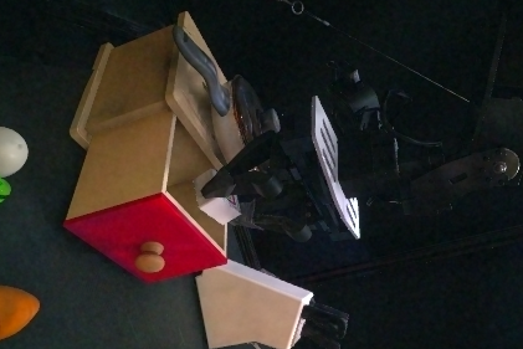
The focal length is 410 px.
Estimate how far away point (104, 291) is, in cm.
36.8
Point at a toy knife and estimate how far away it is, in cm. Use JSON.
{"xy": [314, 313], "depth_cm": 48.6}
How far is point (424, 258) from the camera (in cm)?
66.4
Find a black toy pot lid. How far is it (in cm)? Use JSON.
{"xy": [251, 107], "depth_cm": 42.5}
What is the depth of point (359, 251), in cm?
75.0
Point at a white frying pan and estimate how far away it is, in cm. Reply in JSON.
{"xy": [219, 107], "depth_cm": 39.2}
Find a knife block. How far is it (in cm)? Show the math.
Position in the image: (257, 306)
Edge pixels: (198, 295), (294, 333)
Span in pixels = √((294 - 198)² + (333 - 295)²) = 103 px
True span ≈ 12.8 cm
Distance = focal length · true span / span in pixels = 410 · 12.8 / 103 = 51.0 cm
